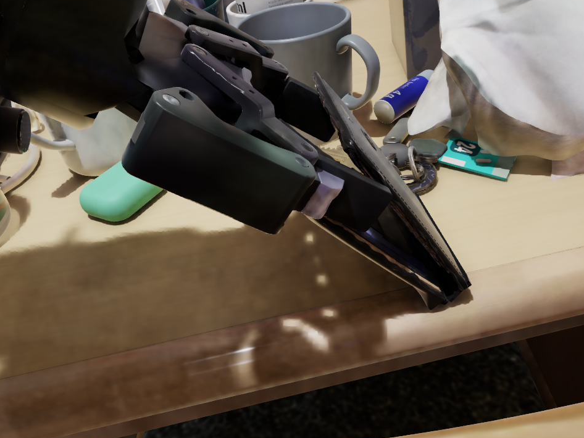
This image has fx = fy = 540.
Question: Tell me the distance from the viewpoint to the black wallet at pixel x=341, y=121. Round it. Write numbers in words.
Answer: nine inches

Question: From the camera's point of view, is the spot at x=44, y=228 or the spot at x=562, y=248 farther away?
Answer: the spot at x=44, y=228

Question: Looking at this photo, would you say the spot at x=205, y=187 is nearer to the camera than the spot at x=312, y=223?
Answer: yes

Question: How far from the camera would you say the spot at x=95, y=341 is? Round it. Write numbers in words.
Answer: eleven inches

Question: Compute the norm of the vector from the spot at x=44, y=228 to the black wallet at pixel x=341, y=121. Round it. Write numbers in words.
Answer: ten inches

